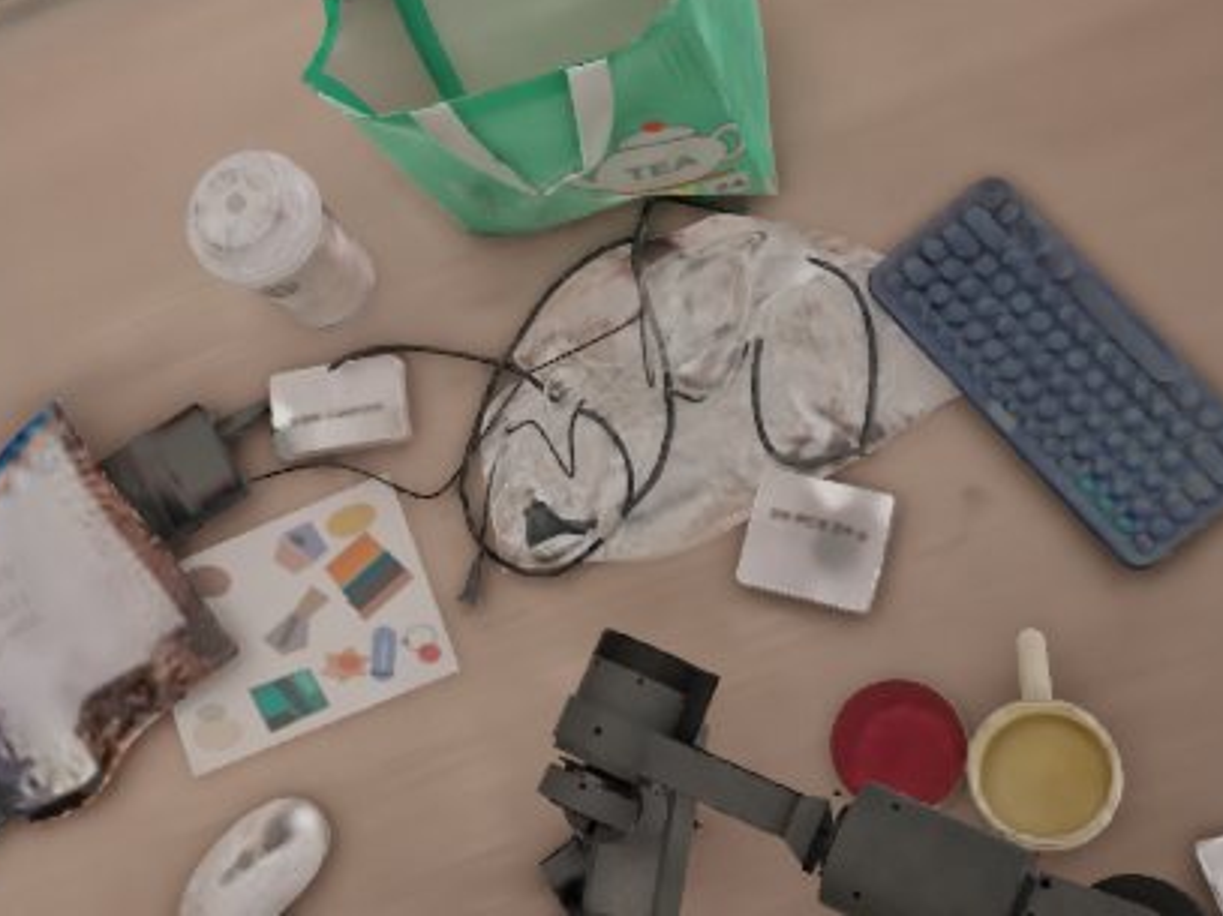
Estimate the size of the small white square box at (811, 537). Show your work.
Real size: about 9.1 cm
Edge pixels: (750, 522), (882, 555)
Size in the image = sqrt((882 - 750)^2 + (555 - 522)^2) = 136 px
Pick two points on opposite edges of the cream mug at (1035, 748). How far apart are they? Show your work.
Real size: about 8.7 cm
Edge pixels: (970, 792), (1087, 714)
Size in the image = sqrt((1087 - 970)^2 + (792 - 714)^2) = 141 px
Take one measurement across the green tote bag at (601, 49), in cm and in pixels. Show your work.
Real size: about 30.5 cm
Edge pixels: (316, 95), (759, 24)
Size in the image = sqrt((759 - 316)^2 + (95 - 24)^2) = 449 px
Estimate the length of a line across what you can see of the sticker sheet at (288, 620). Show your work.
Real size: about 15.3 cm
Edge pixels: (252, 531), (330, 722)
Size in the image = sqrt((330 - 252)^2 + (722 - 531)^2) = 206 px
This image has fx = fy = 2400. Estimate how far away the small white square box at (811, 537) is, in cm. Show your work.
Depth = focal length * real size / size in the image = 2400 * 9.1 / 136 = 160.6 cm
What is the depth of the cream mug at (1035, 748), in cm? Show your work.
Depth = focal length * real size / size in the image = 2400 * 8.7 / 141 = 148.1 cm
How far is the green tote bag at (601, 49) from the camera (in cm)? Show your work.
Depth = focal length * real size / size in the image = 2400 * 30.5 / 449 = 163.0 cm
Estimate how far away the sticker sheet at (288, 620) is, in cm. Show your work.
Depth = focal length * real size / size in the image = 2400 * 15.3 / 206 = 178.3 cm
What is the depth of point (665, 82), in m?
1.556
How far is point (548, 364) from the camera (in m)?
1.708
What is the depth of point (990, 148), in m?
1.670
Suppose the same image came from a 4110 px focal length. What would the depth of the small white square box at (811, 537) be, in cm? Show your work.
Depth = focal length * real size / size in the image = 4110 * 9.1 / 136 = 275.0 cm
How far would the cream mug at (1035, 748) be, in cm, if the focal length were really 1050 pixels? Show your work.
Depth = focal length * real size / size in the image = 1050 * 8.7 / 141 = 64.8 cm
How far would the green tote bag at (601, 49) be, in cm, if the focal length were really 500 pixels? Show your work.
Depth = focal length * real size / size in the image = 500 * 30.5 / 449 = 34.0 cm
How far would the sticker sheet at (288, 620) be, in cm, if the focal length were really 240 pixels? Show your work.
Depth = focal length * real size / size in the image = 240 * 15.3 / 206 = 17.8 cm
